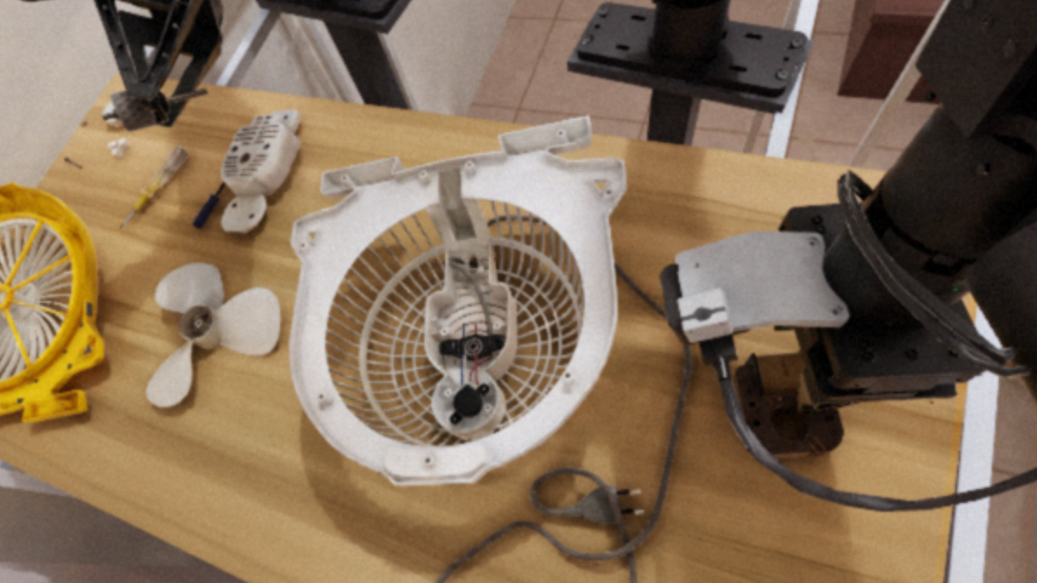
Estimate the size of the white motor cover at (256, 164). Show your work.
Real size ≈ 14.0 cm
Endpoints: (226, 231), (281, 111)
Apparent size = √((281 - 226)² + (231 - 111)²) = 132 px
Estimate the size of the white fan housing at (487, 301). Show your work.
Real size ≈ 24.6 cm
Endpoints: (296, 301), (617, 301)
Apparent size = 617 - 296 = 321 px
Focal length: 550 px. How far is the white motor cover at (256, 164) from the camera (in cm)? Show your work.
Depth = focal length · real size / apparent size = 550 · 14.0 / 132 = 58.3 cm
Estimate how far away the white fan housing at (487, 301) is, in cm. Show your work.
Depth = focal length · real size / apparent size = 550 · 24.6 / 321 = 42.1 cm
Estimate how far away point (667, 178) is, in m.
0.490
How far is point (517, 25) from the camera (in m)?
1.897
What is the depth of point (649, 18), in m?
0.542
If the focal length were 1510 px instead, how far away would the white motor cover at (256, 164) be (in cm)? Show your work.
Depth = focal length · real size / apparent size = 1510 · 14.0 / 132 = 160.2 cm
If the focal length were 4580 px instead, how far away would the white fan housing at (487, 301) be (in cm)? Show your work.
Depth = focal length · real size / apparent size = 4580 · 24.6 / 321 = 351.0 cm
